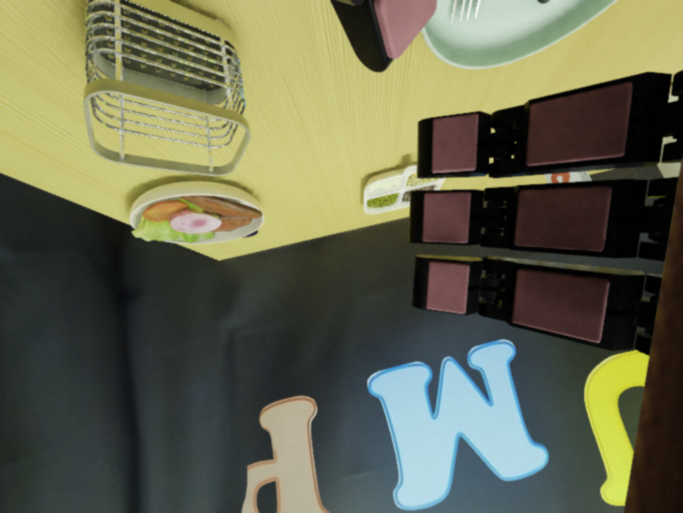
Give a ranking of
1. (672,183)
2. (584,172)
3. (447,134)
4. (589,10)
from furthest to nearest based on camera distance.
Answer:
(584,172) > (589,10) > (447,134) > (672,183)

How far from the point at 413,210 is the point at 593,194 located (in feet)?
0.224

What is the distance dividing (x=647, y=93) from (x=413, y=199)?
0.279 ft

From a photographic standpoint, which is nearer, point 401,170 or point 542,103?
point 542,103

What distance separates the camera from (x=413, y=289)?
150 millimetres

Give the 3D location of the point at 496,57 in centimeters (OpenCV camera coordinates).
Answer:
(16.0, -20.5, 30.3)

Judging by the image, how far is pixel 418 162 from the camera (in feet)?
0.467

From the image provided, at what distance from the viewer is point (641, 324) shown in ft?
0.347

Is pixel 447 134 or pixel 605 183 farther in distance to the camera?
pixel 447 134

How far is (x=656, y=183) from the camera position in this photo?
4.02 inches

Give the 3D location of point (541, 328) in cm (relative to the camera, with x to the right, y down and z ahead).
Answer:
(8.1, 2.9, 12.0)

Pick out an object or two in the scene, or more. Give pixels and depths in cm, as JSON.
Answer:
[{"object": "brown meat", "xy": [199, 200], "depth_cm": 45.4}, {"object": "round pink food slice", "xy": [204, 223], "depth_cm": 52.6}, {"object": "wire cutlery holder", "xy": [201, 28], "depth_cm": 22.3}, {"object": "orange round slice", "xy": [159, 212], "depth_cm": 46.9}, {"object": "white divided tray", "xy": [377, 179], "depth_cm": 52.9}]

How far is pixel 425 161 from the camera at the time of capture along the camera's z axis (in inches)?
5.45

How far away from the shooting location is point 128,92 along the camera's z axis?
17.6cm

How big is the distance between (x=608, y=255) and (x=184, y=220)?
21.21 inches

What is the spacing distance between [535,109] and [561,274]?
6.5 cm

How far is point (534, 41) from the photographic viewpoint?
296 millimetres

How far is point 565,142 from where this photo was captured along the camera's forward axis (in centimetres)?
11.0
